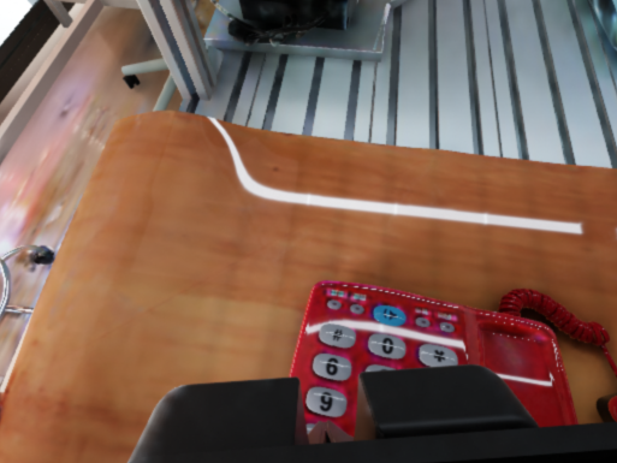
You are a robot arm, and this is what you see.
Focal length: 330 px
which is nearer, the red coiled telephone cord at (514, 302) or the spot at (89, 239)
red coiled telephone cord at (514, 302)
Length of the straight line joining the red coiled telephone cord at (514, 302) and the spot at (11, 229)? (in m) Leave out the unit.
1.468
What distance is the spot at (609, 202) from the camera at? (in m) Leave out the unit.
0.276
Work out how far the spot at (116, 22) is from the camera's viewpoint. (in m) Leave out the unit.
1.561
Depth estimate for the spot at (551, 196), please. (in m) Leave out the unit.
0.280
